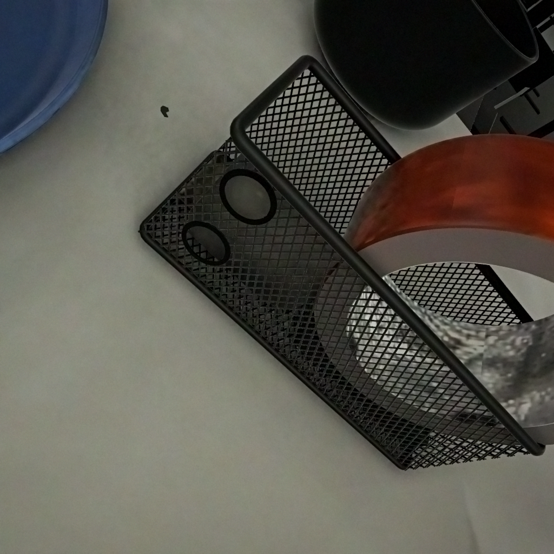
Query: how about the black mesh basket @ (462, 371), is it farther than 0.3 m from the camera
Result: No.
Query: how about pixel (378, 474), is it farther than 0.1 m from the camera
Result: Yes.
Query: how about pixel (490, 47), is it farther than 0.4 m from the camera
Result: No.
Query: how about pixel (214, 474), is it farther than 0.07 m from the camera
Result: Yes.
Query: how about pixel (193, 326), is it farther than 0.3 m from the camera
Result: No.
